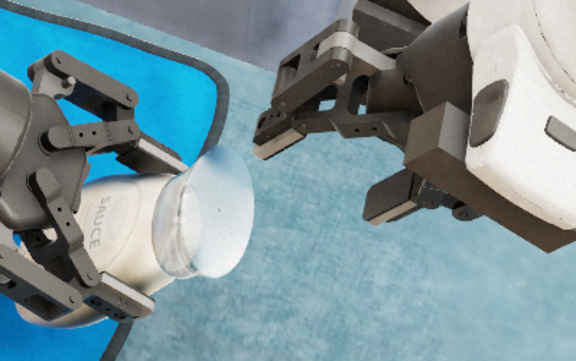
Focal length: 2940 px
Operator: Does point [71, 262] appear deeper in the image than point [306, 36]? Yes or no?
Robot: No.
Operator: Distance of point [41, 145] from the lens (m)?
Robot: Roughly 1.58 metres.
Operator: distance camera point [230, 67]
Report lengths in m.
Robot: Roughly 1.82 metres.
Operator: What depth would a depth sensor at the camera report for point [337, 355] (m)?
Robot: Roughly 1.70 metres.
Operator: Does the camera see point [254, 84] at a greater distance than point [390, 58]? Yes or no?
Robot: Yes.
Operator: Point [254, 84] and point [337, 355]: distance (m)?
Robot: Roughly 0.20 metres.
